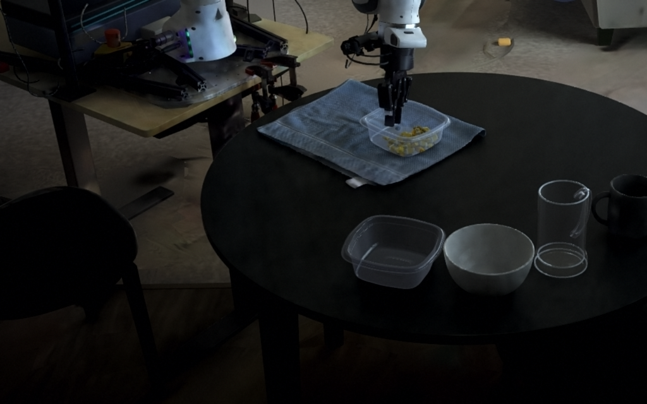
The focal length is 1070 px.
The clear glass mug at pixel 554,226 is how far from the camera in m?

1.89

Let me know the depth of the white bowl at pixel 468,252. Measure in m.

1.97

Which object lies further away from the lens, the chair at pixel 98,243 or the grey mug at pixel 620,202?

chair

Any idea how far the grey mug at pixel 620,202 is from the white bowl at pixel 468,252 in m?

0.30

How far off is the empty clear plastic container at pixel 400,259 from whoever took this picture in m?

2.02

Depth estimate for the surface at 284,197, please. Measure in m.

2.24

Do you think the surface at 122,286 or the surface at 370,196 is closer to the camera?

surface at 370,196

